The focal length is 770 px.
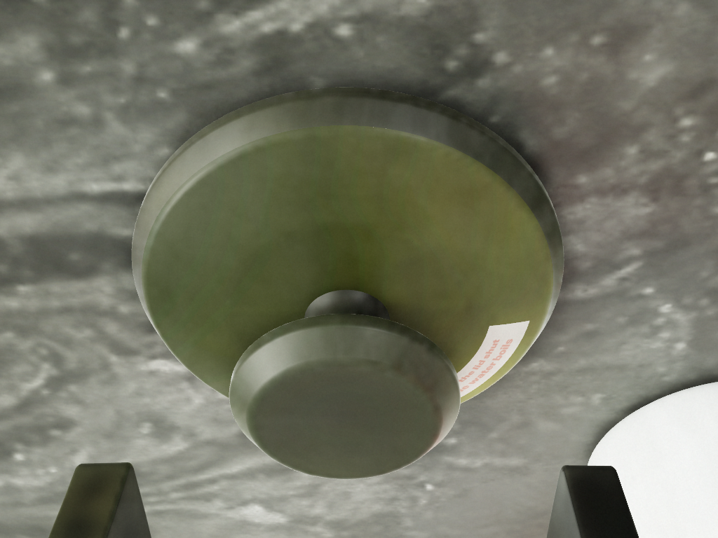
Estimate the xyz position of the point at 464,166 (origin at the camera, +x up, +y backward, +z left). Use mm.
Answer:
(16, -124, -17)

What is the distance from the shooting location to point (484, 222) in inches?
5.10

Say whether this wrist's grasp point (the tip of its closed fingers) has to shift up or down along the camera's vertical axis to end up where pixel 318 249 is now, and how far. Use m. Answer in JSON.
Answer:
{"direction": "up", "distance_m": 0.035}

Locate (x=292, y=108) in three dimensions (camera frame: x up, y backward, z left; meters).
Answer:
(0.025, -0.122, 0.011)

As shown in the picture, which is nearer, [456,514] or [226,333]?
[226,333]

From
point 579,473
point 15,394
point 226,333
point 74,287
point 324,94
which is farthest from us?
point 15,394

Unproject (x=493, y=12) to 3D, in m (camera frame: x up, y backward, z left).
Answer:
(0.042, -0.126, -0.022)

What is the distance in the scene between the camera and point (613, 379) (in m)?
0.19

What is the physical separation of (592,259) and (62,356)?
122 millimetres

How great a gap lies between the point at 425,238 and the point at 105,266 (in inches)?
2.86

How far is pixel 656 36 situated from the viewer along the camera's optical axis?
0.13m

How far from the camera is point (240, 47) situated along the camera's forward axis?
0.13 meters

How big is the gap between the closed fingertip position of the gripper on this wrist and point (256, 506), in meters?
0.12

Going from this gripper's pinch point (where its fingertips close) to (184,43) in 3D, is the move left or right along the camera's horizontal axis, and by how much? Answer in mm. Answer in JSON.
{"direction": "left", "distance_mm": 28}

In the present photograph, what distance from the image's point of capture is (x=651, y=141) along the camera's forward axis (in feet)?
0.47

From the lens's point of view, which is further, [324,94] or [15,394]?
[15,394]

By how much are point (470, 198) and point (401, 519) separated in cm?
13.2

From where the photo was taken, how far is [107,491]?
9.9 centimetres

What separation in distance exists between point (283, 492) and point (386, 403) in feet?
0.36

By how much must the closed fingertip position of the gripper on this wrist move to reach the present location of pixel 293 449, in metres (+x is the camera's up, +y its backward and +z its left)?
(0.001, -0.016, 0.009)

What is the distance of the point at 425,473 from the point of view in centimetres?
21.2

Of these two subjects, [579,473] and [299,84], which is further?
[299,84]

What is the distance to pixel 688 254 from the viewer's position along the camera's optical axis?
0.16 meters

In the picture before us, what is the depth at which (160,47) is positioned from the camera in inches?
5.13

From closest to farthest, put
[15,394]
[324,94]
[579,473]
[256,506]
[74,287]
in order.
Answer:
[579,473] < [324,94] < [74,287] < [15,394] < [256,506]

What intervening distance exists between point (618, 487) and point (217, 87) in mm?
91
